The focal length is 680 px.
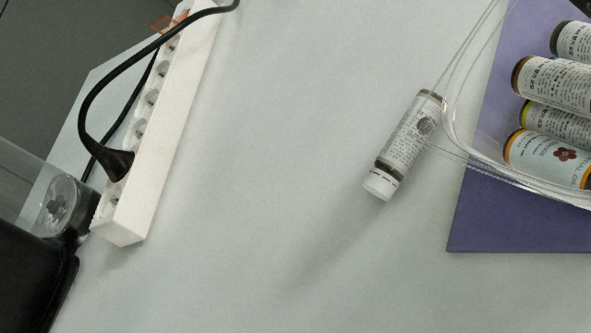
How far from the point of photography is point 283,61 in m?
0.671

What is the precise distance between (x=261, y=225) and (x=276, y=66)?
19.3 cm

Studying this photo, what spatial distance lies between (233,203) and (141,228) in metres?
0.124

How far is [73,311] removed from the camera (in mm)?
699

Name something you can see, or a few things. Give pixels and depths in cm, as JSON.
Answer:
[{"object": "white bottle", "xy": [536, 77], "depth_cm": 36.6}, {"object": "white power strip", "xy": [132, 208], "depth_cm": 66.8}, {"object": "black power cable", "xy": [80, 129], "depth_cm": 66.3}]

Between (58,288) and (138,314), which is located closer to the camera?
(138,314)

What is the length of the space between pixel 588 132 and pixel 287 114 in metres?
0.311

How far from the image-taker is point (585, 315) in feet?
1.078

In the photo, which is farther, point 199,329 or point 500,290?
point 199,329

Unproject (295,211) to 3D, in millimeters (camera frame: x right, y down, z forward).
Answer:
(0, 35, 531)

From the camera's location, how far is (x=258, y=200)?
1.884 feet

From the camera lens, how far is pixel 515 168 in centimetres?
38.2

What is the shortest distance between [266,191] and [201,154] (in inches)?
5.43

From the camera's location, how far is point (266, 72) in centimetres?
68.4

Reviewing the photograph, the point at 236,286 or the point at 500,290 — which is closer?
the point at 500,290

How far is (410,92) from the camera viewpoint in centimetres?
51.0

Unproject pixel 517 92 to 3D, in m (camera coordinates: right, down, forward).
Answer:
(0.125, -0.041, 0.383)

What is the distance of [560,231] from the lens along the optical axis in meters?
0.359
